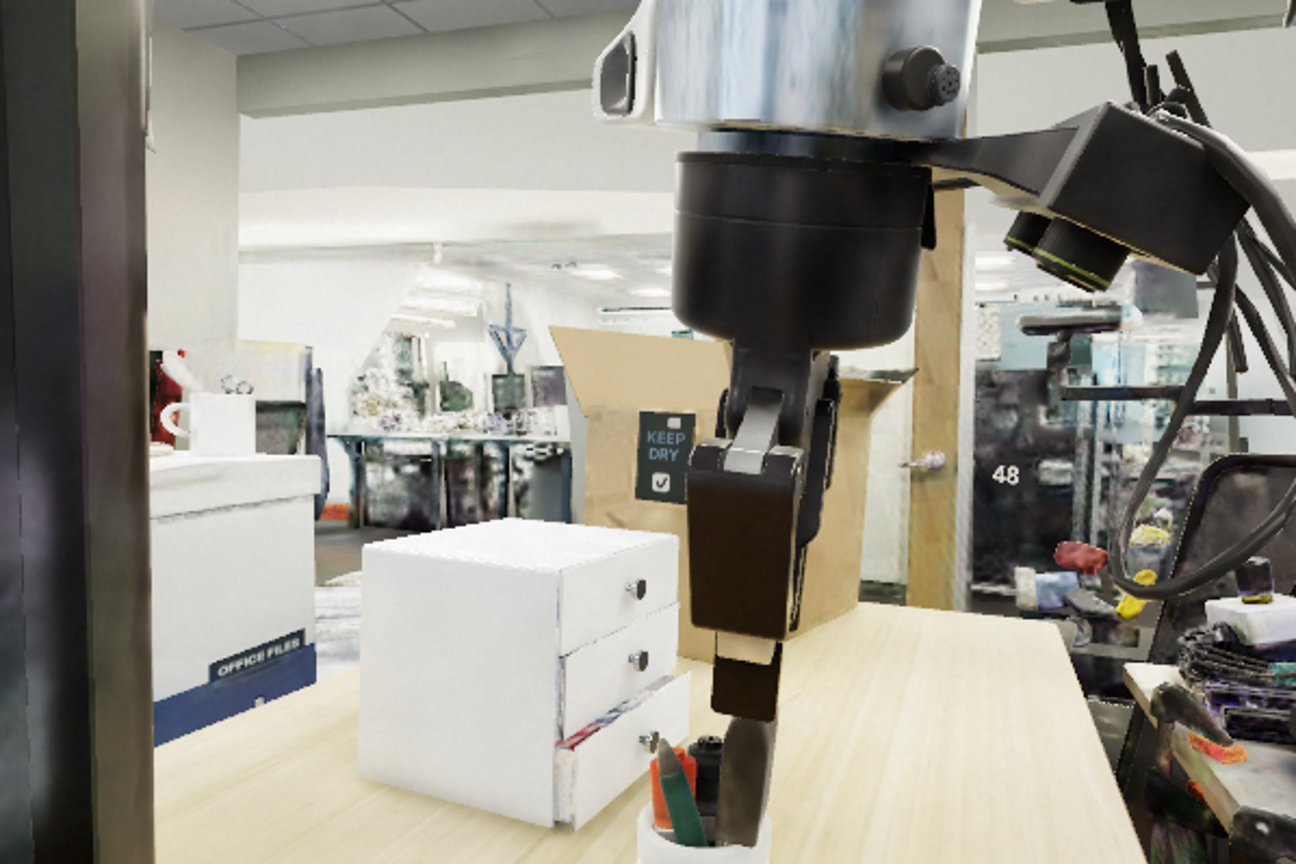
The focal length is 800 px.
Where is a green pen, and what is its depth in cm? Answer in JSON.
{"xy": [679, 784], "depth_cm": 29.4}
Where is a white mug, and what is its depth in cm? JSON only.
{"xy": [217, 436], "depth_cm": 100.4}
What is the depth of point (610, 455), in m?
0.89
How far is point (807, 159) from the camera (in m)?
0.20
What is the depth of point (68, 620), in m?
0.10
